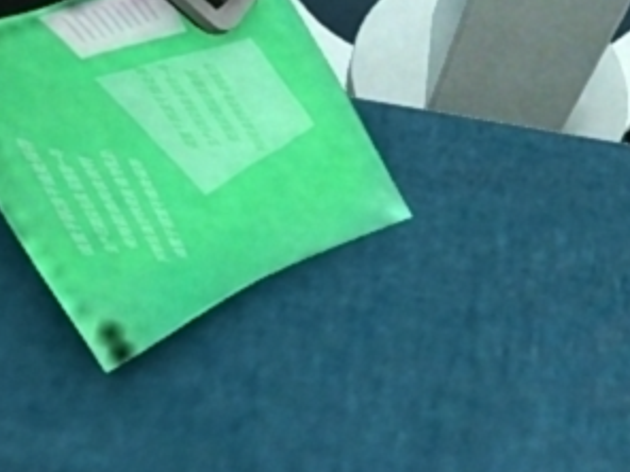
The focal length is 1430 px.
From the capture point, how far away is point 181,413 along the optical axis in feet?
1.150

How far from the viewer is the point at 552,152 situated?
1.315 ft

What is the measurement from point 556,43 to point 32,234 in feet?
1.491

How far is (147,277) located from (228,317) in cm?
2.4

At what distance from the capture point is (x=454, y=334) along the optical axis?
0.370 meters

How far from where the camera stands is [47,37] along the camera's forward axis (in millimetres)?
377

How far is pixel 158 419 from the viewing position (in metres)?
0.349

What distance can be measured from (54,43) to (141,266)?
0.216 ft

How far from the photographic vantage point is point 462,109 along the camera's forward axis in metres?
0.813

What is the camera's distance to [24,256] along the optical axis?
365 millimetres

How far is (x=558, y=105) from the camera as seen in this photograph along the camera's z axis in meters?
0.799

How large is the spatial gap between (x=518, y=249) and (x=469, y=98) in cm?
42.7

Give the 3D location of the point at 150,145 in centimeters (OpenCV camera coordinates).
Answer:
(-4.2, -2.3, 37.0)

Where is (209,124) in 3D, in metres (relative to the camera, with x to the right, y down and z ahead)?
(-0.027, -0.029, 0.377)
